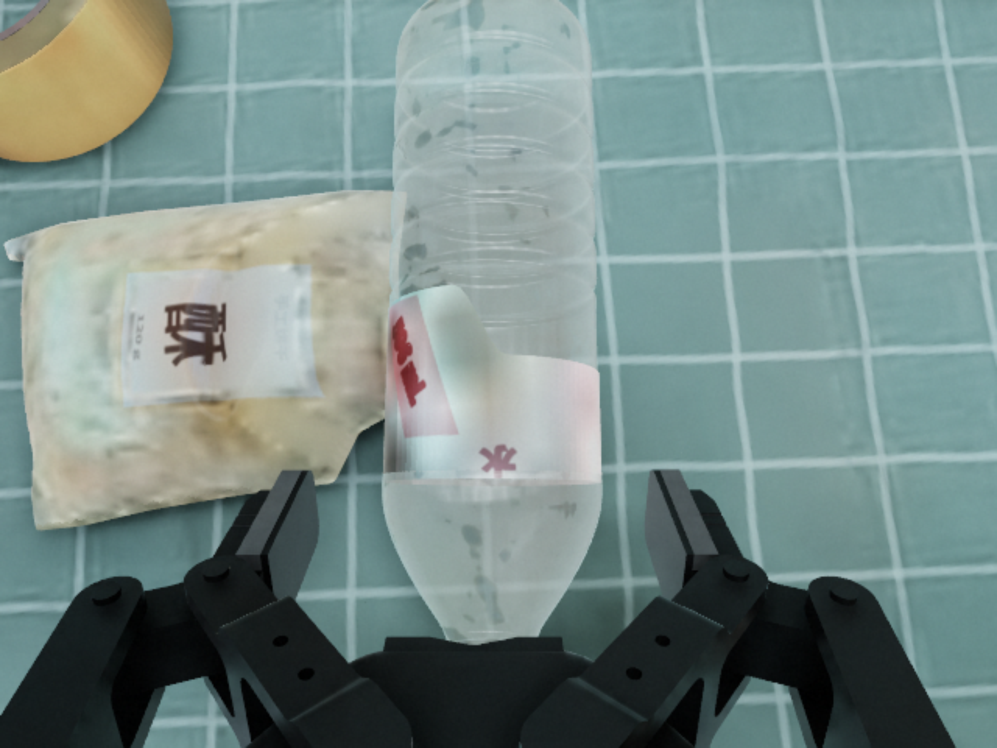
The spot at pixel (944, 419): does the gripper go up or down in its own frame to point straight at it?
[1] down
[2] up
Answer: 1
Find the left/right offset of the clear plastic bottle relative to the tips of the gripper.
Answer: 0.3 cm right
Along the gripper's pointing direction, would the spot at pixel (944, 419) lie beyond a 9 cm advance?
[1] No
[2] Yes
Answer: 1
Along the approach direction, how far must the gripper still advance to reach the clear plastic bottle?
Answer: 1.0 cm
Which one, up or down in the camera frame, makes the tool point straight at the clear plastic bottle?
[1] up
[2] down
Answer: 1
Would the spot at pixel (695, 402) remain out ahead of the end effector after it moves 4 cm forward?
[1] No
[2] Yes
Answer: 2
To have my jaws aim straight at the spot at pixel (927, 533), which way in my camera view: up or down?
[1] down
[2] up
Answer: 1
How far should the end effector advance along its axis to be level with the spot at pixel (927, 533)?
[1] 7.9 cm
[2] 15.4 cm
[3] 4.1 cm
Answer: 3
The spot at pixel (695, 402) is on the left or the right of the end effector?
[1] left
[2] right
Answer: 2
